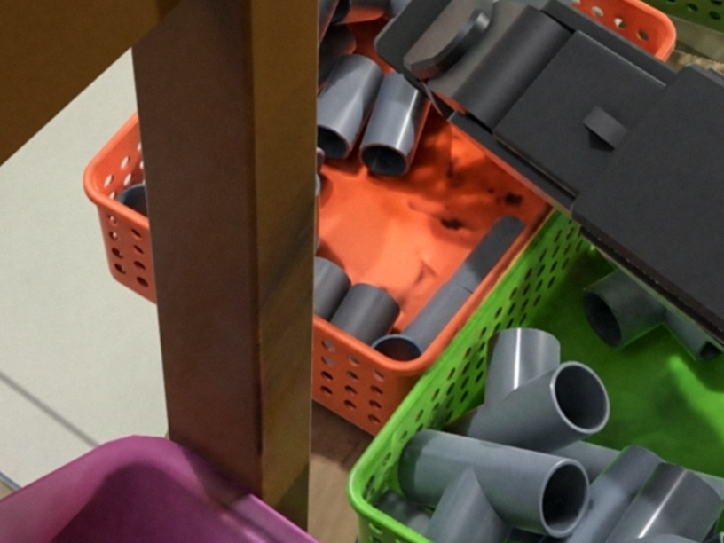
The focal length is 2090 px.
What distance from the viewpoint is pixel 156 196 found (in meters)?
0.684

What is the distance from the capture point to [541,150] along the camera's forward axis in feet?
3.032

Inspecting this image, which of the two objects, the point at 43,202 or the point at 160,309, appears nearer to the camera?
the point at 160,309

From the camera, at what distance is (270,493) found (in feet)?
2.688

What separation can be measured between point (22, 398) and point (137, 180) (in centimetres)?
28.5

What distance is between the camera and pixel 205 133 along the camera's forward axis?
0.633 m

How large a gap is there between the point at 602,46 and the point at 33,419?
579 millimetres

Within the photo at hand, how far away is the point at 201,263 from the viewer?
697mm

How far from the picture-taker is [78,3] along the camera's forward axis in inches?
20.07

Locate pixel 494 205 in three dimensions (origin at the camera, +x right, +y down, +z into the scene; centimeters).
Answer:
(7.6, -3.8, 120.2)

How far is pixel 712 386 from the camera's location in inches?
44.94

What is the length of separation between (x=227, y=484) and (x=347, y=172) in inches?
16.97

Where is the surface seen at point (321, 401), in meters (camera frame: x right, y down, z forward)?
(-0.022, 0.069, 1.120)

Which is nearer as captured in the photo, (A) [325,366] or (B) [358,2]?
(A) [325,366]

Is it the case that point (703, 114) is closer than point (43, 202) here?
Yes

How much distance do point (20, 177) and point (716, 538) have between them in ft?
2.165

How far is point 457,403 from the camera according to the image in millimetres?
1103
